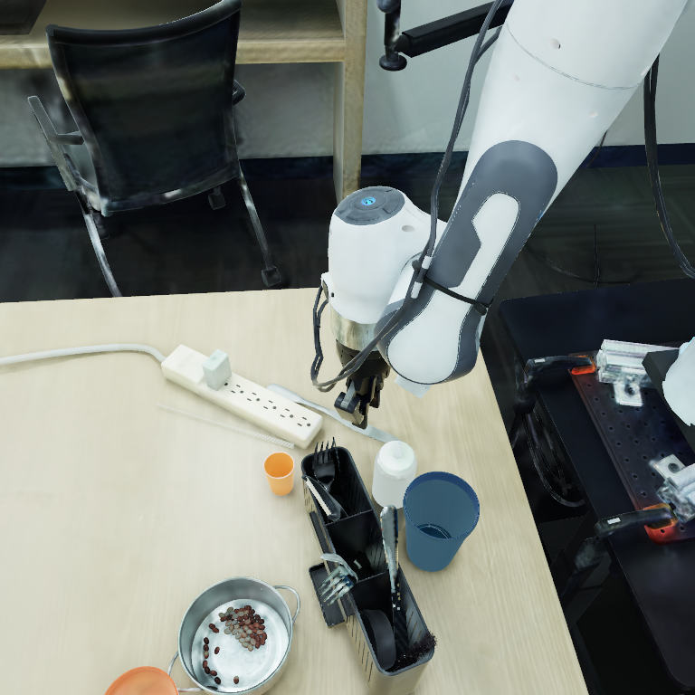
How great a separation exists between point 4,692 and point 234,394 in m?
0.440

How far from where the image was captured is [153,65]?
144.8 centimetres

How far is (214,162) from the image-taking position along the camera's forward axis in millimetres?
1761

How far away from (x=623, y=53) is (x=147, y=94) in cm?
133.0

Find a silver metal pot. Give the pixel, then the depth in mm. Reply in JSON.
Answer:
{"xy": [270, 659], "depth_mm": 718}

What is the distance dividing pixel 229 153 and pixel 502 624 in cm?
143.5

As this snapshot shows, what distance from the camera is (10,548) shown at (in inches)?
31.42

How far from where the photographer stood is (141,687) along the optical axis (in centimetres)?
65.8

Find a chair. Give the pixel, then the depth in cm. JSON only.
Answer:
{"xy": [129, 79], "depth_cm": 145.6}

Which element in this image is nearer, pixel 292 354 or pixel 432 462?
pixel 432 462

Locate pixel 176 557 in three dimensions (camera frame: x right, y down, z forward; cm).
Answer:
(-21.3, 26.1, 79.5)

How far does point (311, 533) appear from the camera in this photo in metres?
0.820

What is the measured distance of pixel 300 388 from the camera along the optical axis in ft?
3.203

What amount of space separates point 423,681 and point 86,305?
783 mm

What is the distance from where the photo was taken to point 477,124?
19.58 inches

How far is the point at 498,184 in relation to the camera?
1.559 ft

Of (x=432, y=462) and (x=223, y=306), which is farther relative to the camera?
(x=223, y=306)

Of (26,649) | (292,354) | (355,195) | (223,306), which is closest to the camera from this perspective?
(355,195)

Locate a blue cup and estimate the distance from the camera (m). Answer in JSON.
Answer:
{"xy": [443, 524], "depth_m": 0.811}

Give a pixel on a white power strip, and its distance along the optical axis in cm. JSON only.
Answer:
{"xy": [243, 404], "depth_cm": 92.0}

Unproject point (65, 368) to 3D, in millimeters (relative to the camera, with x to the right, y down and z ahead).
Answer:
(-437, 33, 992)
